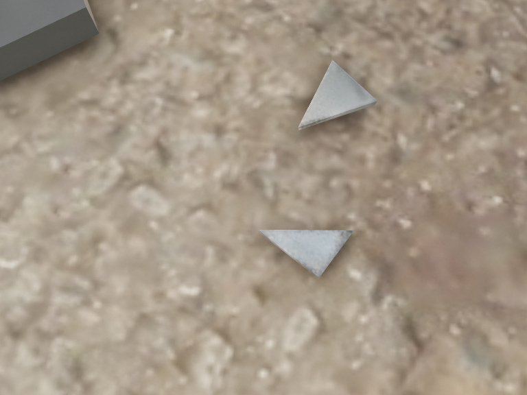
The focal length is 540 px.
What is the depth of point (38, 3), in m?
0.154
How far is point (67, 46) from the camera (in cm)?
16.5
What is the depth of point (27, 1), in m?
0.154
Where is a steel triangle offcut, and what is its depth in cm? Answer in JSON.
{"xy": [320, 246], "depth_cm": 15.1}
